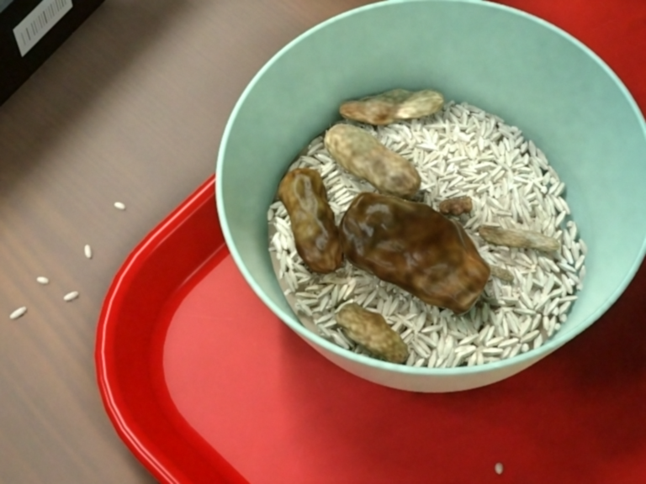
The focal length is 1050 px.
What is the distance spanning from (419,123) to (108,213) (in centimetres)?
10.6

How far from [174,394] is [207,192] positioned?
2.48 inches

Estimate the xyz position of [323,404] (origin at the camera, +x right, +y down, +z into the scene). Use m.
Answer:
(0.000, 0.047, 0.305)

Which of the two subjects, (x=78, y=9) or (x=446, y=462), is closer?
(x=446, y=462)

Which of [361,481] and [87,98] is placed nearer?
[361,481]

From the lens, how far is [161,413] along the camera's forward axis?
0.30 m

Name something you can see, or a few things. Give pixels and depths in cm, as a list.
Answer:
- food crumb (452, 207): 30.6 cm
- brown food scrap (301, 188): 30.8 cm
- slender brown strip (536, 241): 30.8 cm
- lumpy yellowish-brown chunk (349, 320): 29.0 cm

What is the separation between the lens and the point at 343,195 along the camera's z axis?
12.31 inches

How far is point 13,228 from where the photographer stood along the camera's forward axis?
0.34m

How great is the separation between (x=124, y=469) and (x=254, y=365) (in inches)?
1.90

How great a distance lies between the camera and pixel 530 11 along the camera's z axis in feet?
1.20

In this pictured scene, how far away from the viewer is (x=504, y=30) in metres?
0.31

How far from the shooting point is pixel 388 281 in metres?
0.29

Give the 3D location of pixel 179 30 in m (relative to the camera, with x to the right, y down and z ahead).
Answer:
(-0.052, -0.077, 0.378)

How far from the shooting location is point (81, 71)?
14.66 inches

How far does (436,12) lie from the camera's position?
0.31 meters

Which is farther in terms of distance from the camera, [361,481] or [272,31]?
[272,31]

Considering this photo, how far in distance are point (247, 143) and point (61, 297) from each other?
0.267ft
